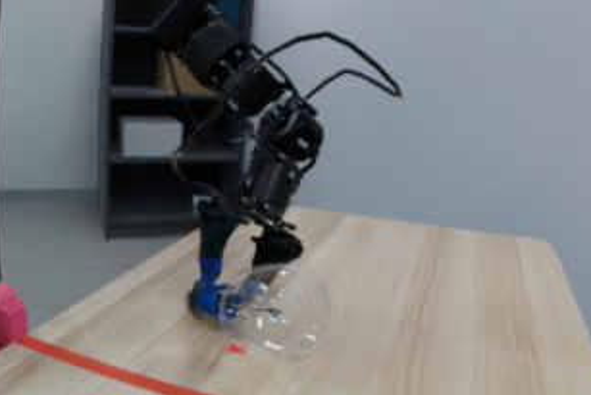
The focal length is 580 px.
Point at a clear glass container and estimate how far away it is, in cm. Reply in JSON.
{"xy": [266, 313], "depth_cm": 51.2}
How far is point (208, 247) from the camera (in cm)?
60.5
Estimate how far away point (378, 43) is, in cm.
186.2
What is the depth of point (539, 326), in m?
0.659
